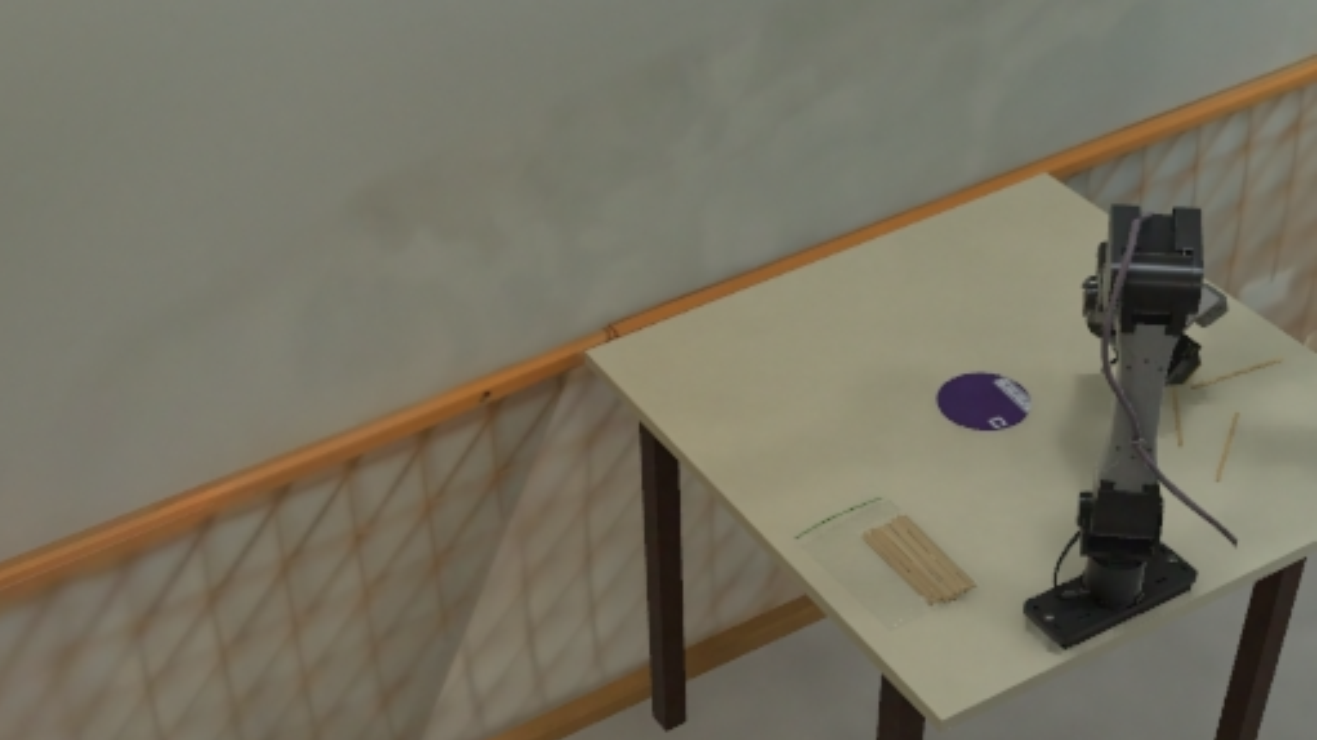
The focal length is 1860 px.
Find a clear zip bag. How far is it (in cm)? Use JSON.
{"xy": [908, 563], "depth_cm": 218.5}
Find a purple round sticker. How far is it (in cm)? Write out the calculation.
Location: (983, 395)
Opposite edges: (935, 400), (1030, 400)
Size in the image = 1030 − 935 = 95 px
Actual size ≈ 12.1 cm
Depth = focal length × actual size / size in the image = 1860 × 12.1 / 95 = 236.9 cm
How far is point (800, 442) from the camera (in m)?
2.382
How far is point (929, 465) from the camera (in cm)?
232.7
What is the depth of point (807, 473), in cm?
233.6
